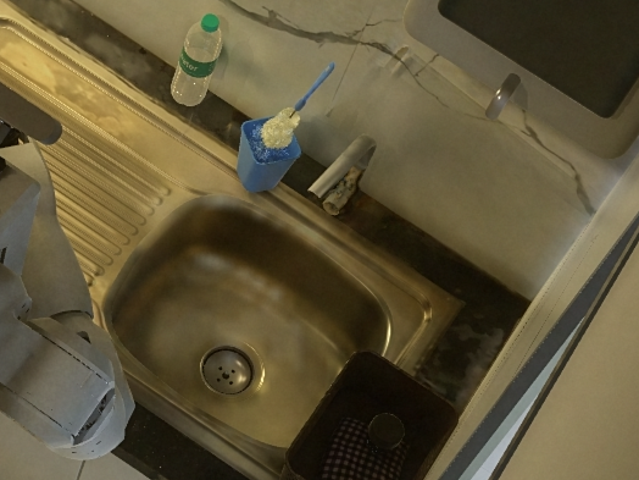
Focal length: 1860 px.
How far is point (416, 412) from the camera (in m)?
2.826
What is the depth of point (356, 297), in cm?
300.5
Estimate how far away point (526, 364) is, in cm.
204.0
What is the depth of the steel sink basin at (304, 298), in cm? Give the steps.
Physical span ~ 33.4 cm
Edge pixels: (183, 402), (311, 238)
Span in the image = sqrt((311 - 183)**2 + (402 - 238)**2) = 208 px
Distance = focal length * physical span / span in the image = 1860 * 33.4 / 208 = 298.7 cm
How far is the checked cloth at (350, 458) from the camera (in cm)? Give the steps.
Physical span ~ 11.9 cm
Edge pixels: (324, 450), (399, 475)
Span in the image = sqrt((399 - 324)**2 + (475 - 450)**2) = 79 px
Distance = focal length * physical span / span in the image = 1860 * 11.9 / 79 = 280.2 cm
